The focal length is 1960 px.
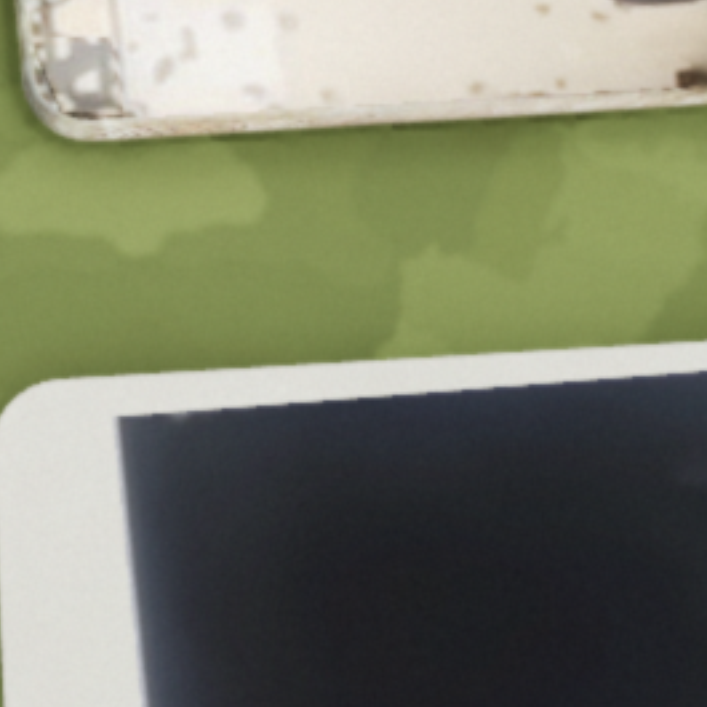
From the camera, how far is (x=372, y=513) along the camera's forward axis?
0.275 m

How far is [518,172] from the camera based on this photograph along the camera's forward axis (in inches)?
11.97

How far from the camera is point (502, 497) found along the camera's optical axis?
27.9 cm

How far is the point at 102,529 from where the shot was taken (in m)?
0.269

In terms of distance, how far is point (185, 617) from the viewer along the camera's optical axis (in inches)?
10.47

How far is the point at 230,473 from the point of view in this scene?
27.4 centimetres

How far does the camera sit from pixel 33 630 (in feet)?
0.862

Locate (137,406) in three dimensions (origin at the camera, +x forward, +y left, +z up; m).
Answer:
(0.276, 0.030, -0.007)

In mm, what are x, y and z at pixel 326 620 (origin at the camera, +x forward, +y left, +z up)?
(268, 4, -36)

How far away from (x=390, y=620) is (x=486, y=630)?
13 millimetres

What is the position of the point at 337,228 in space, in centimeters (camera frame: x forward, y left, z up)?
(29.6, 0.2, 1.9)

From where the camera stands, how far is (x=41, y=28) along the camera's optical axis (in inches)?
11.75

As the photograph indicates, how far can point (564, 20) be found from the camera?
312mm

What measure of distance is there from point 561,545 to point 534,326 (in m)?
0.036
